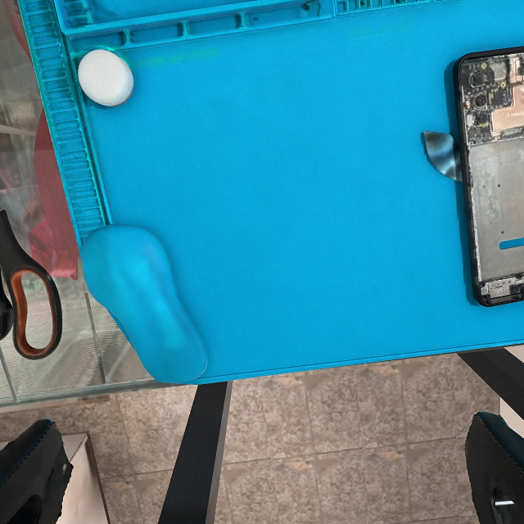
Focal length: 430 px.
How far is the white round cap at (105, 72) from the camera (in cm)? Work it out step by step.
Actual size ≈ 3.2 cm
Edge pixels: (105, 50), (105, 105)
Size in the image = 105 - 50 = 55 px
Depth = focal length · actual size / size in the image = 430 · 3.2 / 55 = 25.0 cm
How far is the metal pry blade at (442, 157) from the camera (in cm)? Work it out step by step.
Actual size ≈ 2.9 cm
Edge pixels: (440, 132), (445, 175)
Size in the image = √((445 - 440)² + (175 - 132)²) = 43 px
Depth = focal length · actual size / size in the image = 430 · 2.9 / 43 = 29.0 cm
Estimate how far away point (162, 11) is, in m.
0.270
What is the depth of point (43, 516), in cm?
8.7
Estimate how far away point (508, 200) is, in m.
0.292
